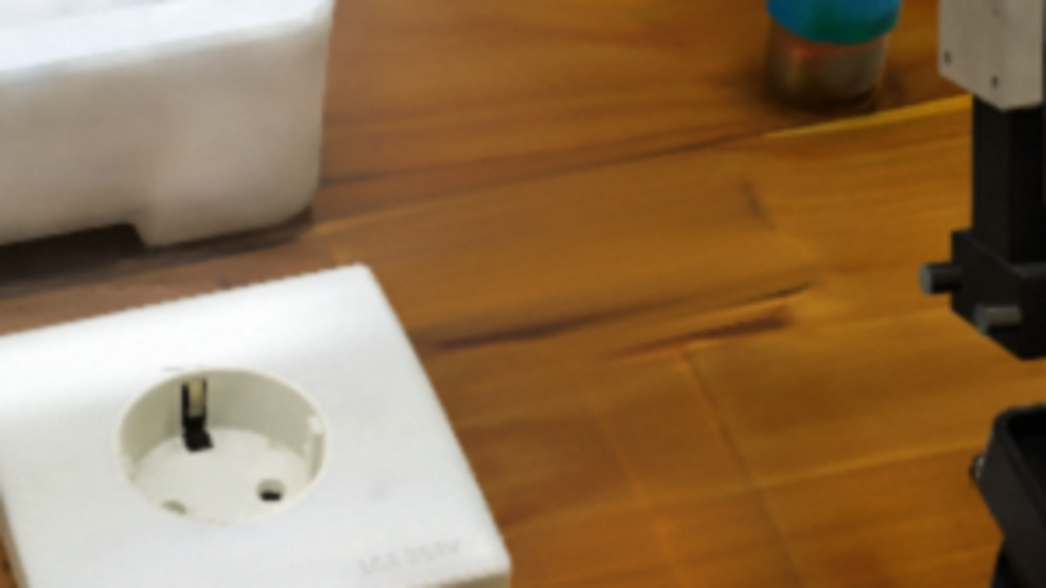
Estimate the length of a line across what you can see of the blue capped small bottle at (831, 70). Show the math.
Actual size ≈ 2.5 cm
Endpoints: (763, 62), (881, 77)
Size in pixels = sqrt((881 - 763)^2 + (77 - 62)^2) = 119 px
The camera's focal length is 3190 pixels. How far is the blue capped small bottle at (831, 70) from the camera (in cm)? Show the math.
Distance from the camera = focal length * actual size / size in pixels = 3190 * 2.5 / 119 = 67.0 cm
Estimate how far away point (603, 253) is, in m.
0.65
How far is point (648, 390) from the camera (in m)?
0.62
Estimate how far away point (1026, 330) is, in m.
0.40
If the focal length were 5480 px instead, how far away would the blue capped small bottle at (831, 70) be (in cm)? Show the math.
Distance from the camera = focal length * actual size / size in pixels = 5480 * 2.5 / 119 = 115.1 cm
